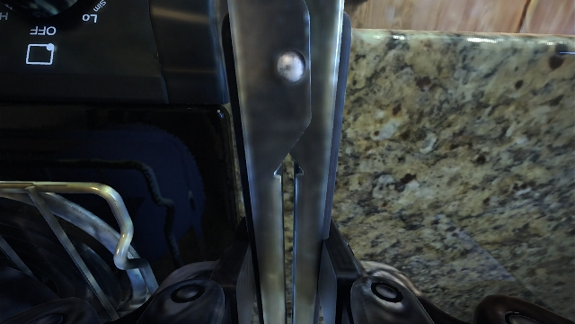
As the gripper's camera sees it, which way, up or down, to aim at the point at (127, 4)? up
What side-to-side motion aligns the claw with the metal wire rack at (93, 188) (m)? left 0.111 m
In the wrist camera image, what side-to-side and up-down translation aligns the tool tip with the point at (153, 5) (m)? left 0.063 m; up 0.102 m
L/R offset to the point at (127, 4) from the tips (m)? left 0.086 m
need to line the fingers up with the point at (67, 27), which way, left or right? left
How far must I push the gripper forward so the fingertips line up with the metal wire rack (m)? 0.033 m
